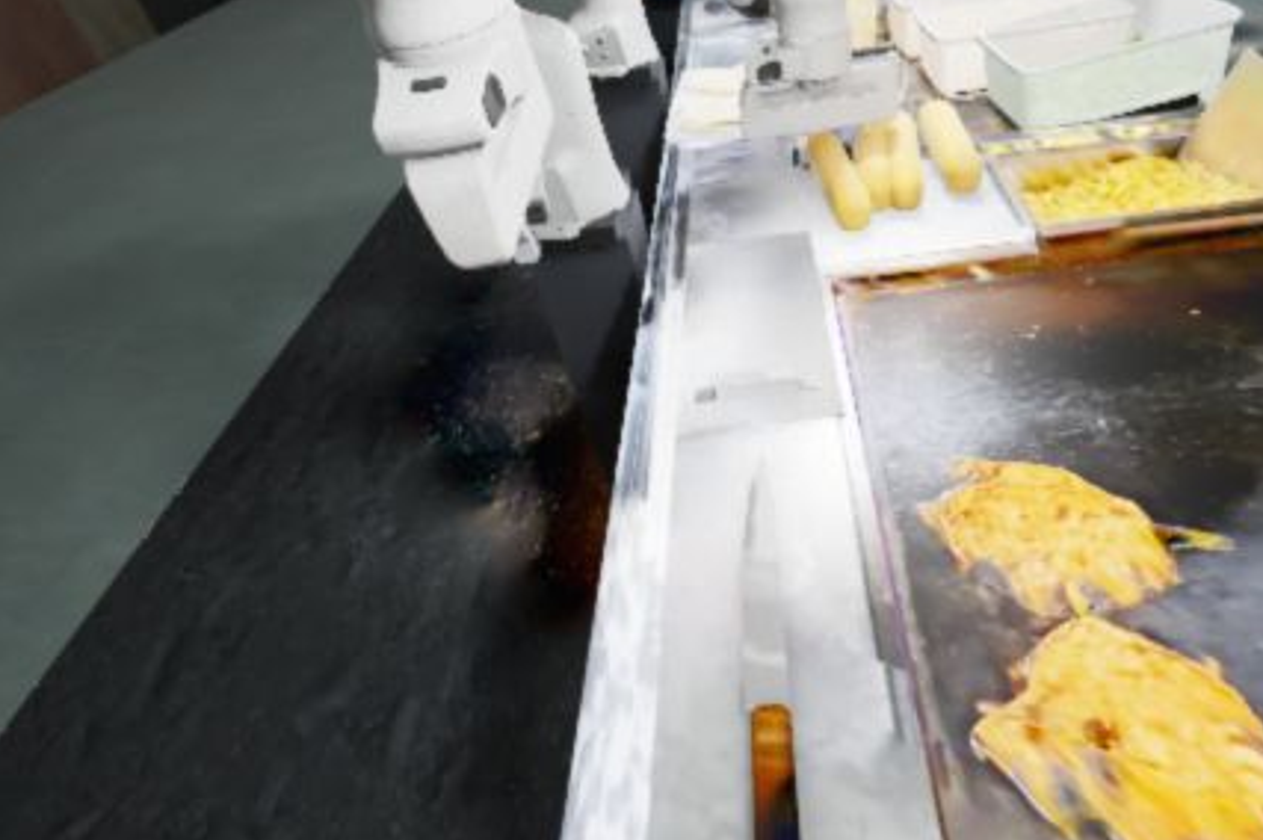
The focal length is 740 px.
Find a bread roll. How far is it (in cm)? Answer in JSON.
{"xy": [820, 155], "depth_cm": 94.2}
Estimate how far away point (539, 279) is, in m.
1.02
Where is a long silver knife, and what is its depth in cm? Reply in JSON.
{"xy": [761, 619], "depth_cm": 48.9}
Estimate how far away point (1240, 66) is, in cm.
87.3
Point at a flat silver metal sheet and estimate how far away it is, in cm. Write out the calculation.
Location: (740, 356)
Edges: (680, 339), (827, 323)
Apparent size = √((827 − 680)² + (339 − 323)²) = 148 px
Physical size ≈ 14.6 cm
Distance = focal length × physical size ÷ apparent size = 740 × 14.6 ÷ 148 = 73.0 cm
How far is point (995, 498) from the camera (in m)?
0.56
